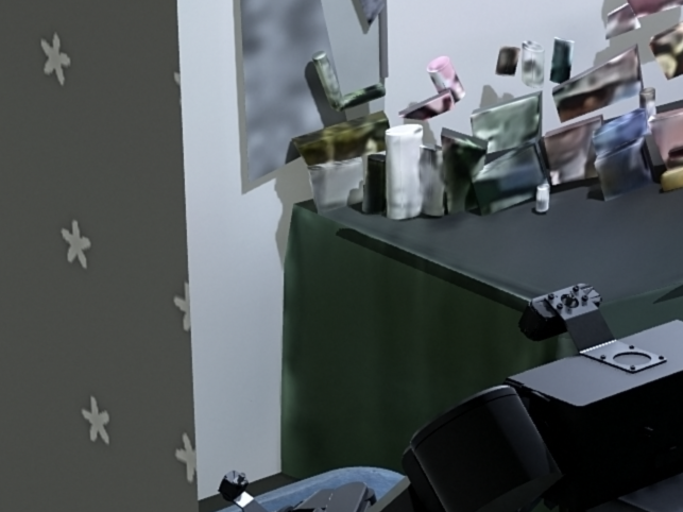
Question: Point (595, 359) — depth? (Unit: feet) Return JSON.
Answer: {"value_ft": 10}

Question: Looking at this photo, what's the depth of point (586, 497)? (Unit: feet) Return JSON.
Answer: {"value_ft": 9}

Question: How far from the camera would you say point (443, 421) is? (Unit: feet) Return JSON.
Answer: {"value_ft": 9}

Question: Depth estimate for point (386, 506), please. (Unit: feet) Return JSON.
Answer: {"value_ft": 10}

